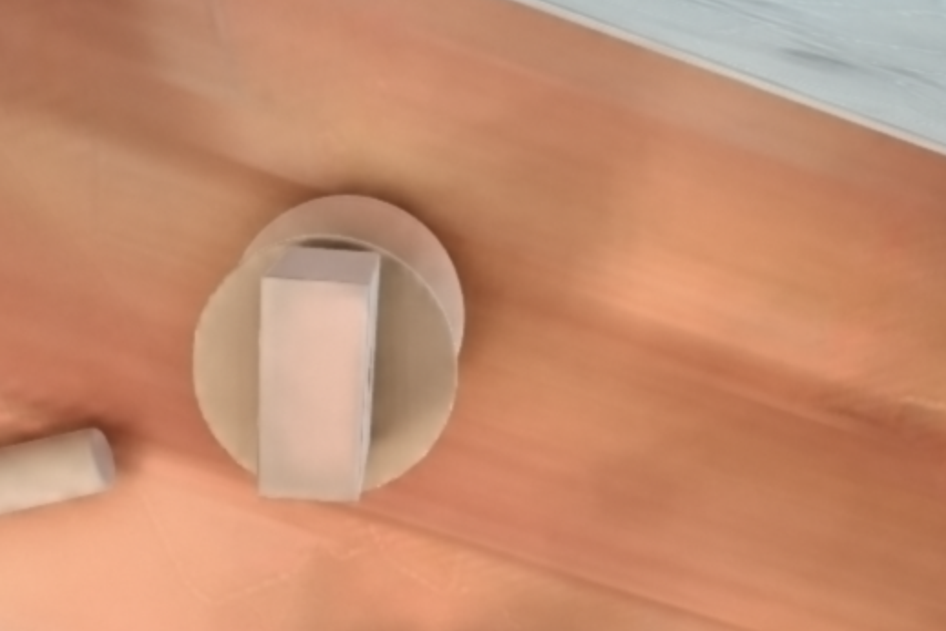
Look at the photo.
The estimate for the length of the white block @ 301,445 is 4 centimeters.
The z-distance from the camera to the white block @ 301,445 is 13 centimeters.
